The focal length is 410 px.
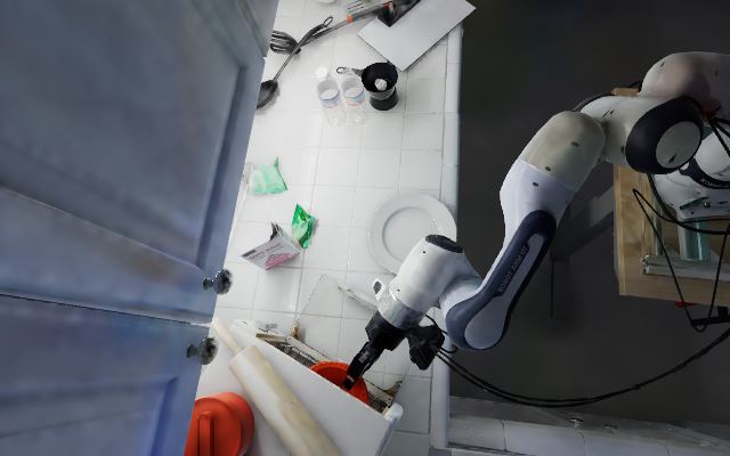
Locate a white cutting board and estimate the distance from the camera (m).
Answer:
(431, 13), 1.178 m

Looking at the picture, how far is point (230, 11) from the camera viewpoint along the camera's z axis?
48.9 centimetres

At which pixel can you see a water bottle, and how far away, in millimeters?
[358, 115], 1053 millimeters

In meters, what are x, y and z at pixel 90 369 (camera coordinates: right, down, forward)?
(-0.212, 0.110, 0.313)

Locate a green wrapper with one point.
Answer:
(262, 178)

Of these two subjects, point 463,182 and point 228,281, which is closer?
point 228,281

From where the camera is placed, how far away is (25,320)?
0.26 m

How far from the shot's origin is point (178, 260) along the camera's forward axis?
0.42 metres

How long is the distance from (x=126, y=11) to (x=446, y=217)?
77.4 cm

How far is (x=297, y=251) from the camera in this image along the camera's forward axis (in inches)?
39.12

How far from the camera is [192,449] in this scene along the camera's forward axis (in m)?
0.67

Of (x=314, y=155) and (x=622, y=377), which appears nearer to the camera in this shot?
(x=314, y=155)

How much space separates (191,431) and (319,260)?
45.6 centimetres

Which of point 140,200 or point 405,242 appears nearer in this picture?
point 140,200

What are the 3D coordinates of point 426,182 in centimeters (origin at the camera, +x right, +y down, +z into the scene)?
(15.6, -11.5, 103.3)

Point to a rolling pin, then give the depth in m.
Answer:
(251, 371), 0.691 m

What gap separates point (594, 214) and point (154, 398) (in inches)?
53.27

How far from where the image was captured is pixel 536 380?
5.601 ft

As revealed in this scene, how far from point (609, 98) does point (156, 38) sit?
26.80 inches

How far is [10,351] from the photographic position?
250mm

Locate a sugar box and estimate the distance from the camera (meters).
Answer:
(266, 253), 0.916 meters

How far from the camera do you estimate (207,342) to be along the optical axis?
437 mm
